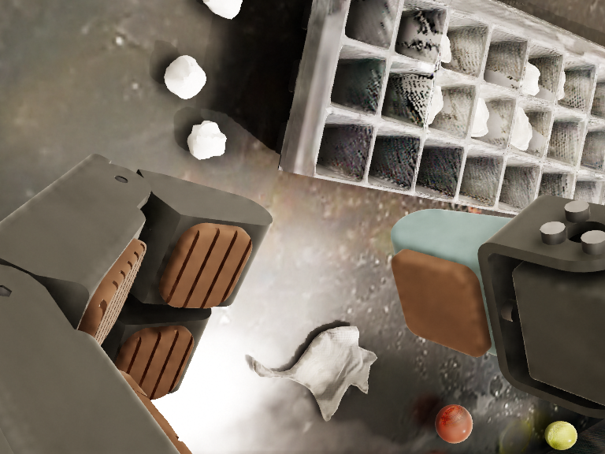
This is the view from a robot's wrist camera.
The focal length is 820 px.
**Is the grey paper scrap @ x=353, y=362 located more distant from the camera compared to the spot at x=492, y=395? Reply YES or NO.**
NO

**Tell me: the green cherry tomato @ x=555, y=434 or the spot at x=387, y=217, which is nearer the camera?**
The spot at x=387, y=217 is in front.

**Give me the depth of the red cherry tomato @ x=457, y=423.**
43 centimeters, roughly.

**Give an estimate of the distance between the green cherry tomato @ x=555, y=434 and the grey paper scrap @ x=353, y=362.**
17 centimeters

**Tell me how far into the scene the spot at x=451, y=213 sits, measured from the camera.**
It's about 16 centimeters away.

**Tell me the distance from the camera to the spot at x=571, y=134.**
Roughly 41 centimeters from the viewpoint.

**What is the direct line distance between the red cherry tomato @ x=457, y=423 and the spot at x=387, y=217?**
~12 centimeters

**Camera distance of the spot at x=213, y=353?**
Looks like 35 centimeters.

